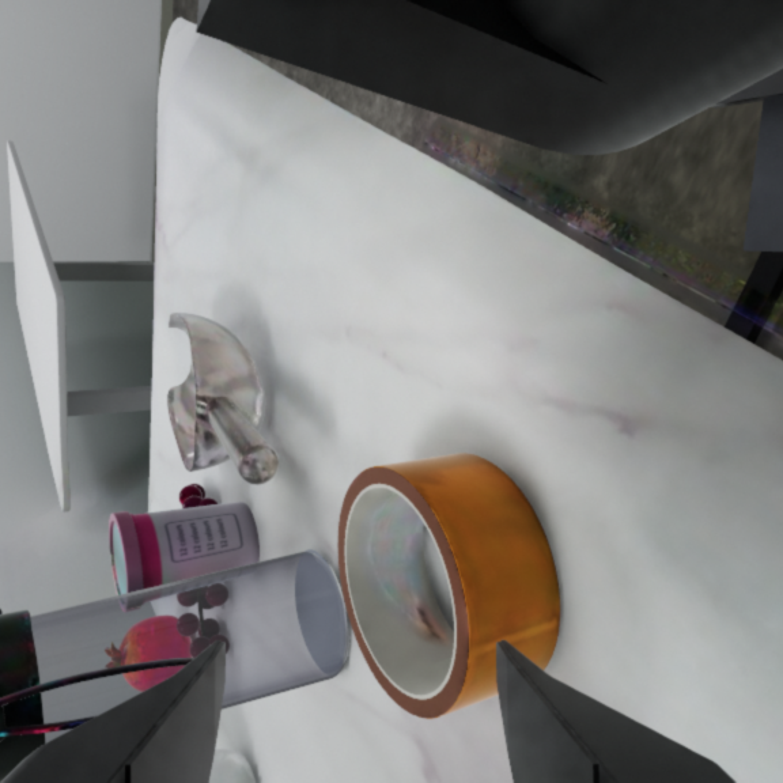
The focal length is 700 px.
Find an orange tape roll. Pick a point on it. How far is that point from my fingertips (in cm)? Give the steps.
Where the fingertips would meet: pixel (360, 663), depth ≈ 19.2 cm
Orange tape roll: pixel (423, 676), depth ≈ 28.2 cm
Forward = object depth − fingertip depth = 28.2 − 19.2 = 9.0 cm
Right of the fingertips ≈ 2.6 cm
Down from the fingertips ≈ 4.0 cm
Total distance = √(forward² + right² + down²) = √(9.0² + 2.6² + 4.0²) = 10.2 cm
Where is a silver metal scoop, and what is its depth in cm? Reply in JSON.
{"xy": [211, 411], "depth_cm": 43.1}
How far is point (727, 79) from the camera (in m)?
0.064
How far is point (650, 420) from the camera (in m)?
0.215
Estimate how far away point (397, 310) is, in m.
0.329
